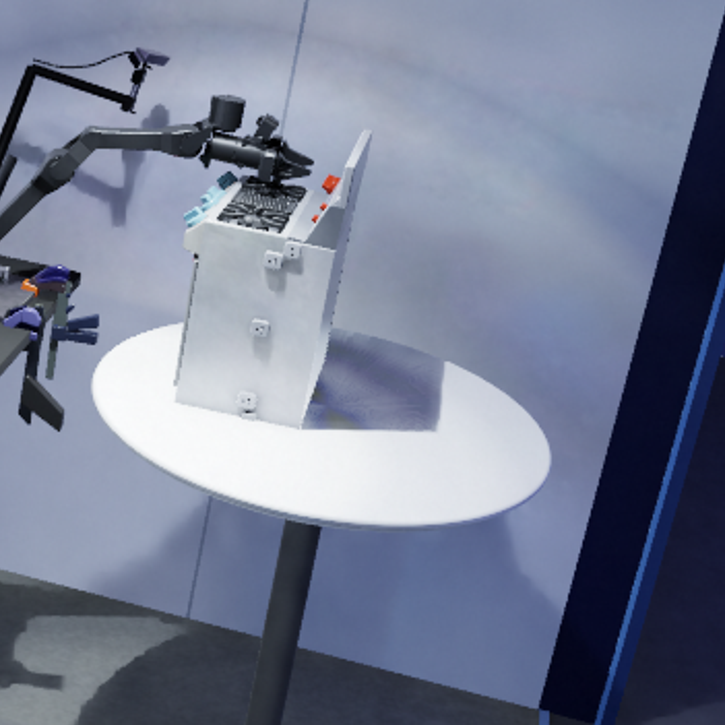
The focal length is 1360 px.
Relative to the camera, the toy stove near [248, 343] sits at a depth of two hundred fifty-four centimetres.
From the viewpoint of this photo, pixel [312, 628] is three hundred seventy-nine centimetres away.
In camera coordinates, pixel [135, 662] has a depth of three hundred sixty-two centimetres.
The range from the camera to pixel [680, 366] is three hundred thirty-six centimetres.
